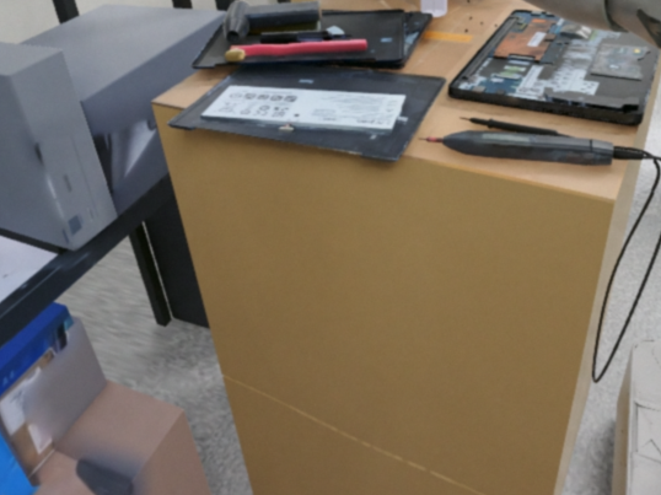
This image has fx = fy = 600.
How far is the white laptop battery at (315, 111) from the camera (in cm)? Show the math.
Physical span ≈ 23.4 cm
Edge pixels: (209, 106), (404, 116)
Span in pixels = √((404 - 209)² + (116 - 106)²) = 195 px
Depth = focal length × physical span / span in pixels = 600 × 23.4 / 195 = 72.0 cm
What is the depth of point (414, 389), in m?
0.79
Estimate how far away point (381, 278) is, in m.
0.71
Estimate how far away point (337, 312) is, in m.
0.79
